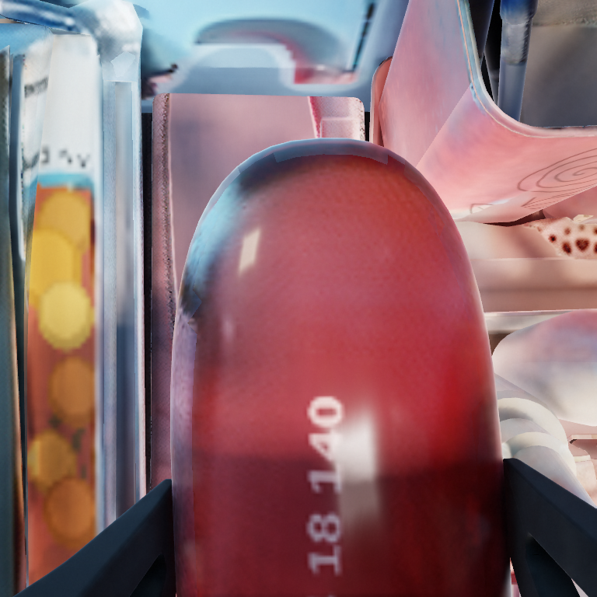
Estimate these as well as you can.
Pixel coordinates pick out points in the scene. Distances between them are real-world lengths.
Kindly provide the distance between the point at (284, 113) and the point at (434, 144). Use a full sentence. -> Going straight from the point at (284, 113) to the point at (434, 144) covers 89 millimeters.
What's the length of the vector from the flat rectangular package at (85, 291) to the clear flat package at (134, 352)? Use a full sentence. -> The distance from the flat rectangular package at (85, 291) to the clear flat package at (134, 352) is 28 millimeters.
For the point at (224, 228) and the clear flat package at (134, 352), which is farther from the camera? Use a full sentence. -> Seen from the camera, of the point at (224, 228) and the clear flat package at (134, 352) the further one is the clear flat package at (134, 352).
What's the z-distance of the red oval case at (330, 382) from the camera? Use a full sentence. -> Seen from the camera, the red oval case at (330, 382) lies at a depth of 89 millimeters.
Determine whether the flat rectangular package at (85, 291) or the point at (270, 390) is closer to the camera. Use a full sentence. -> Weighing the flat rectangular package at (85, 291) against the point at (270, 390) for camera distance, the nearer is the point at (270, 390).
